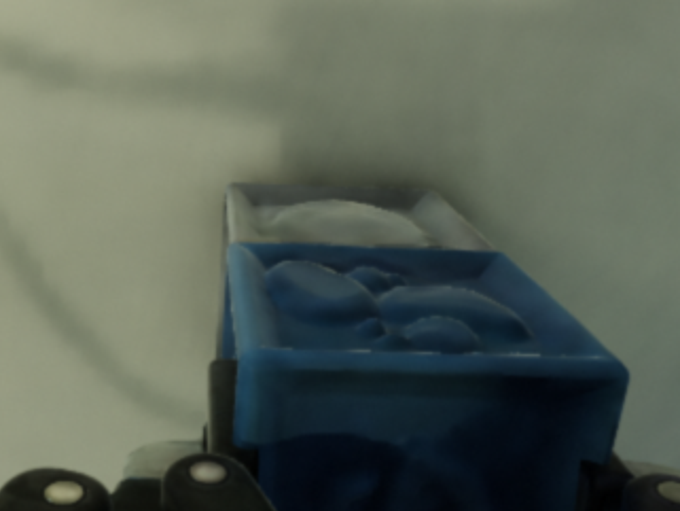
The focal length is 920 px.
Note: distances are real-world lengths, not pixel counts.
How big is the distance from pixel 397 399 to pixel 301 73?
116 mm

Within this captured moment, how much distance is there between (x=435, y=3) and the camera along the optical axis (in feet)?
0.76

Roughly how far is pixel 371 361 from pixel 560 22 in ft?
0.45

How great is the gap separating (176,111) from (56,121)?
1.21 inches

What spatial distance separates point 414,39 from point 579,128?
0.05m

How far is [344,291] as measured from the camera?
155 millimetres

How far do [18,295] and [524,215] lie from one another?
0.14 metres

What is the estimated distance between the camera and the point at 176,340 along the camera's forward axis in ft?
0.81

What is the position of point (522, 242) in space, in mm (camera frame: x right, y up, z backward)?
(46, 3, -254)

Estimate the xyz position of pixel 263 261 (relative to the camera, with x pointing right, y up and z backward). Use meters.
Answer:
(-0.014, -0.001, -0.173)

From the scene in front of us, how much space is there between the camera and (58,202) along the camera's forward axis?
9.14 inches

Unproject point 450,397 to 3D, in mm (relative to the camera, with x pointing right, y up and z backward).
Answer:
(15, -21, -139)

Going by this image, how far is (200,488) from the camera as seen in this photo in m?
0.12

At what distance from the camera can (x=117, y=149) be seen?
23.0 centimetres

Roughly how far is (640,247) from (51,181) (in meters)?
0.15

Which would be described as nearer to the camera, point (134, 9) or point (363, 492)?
point (363, 492)

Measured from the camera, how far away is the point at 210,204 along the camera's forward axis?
0.782ft

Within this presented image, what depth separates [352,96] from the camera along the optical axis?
235 mm

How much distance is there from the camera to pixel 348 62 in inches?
9.15
